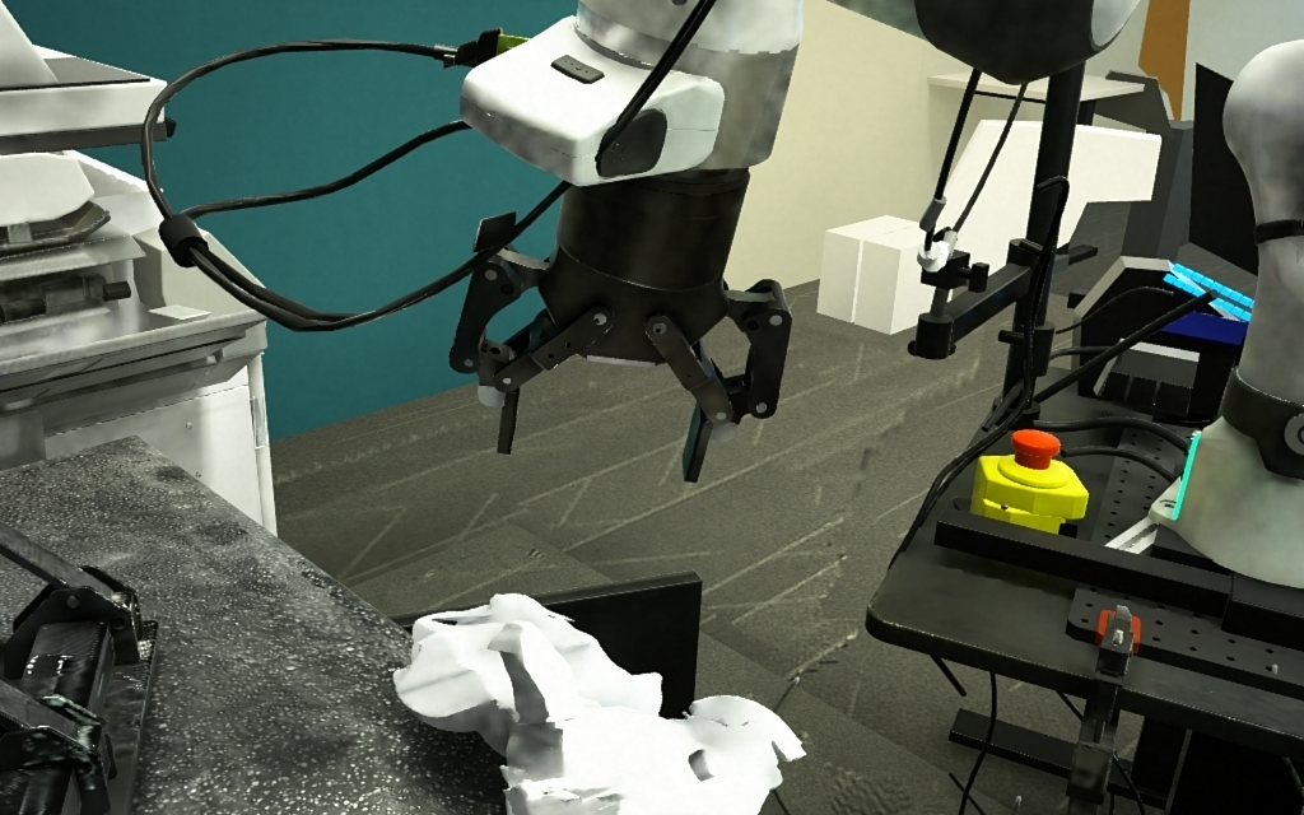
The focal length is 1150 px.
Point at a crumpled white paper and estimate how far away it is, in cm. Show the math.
Pixel: (564, 763)
Edges: (506, 718), (780, 718)
Size in pixels = 780 − 506 = 274 px
Physical size ≈ 11.8 cm
Distance from the camera = focal length × physical size ÷ size in pixels = 1150 × 11.8 ÷ 274 = 49.5 cm
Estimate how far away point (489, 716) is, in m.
0.503
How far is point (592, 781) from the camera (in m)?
0.442
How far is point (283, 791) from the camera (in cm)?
51.5
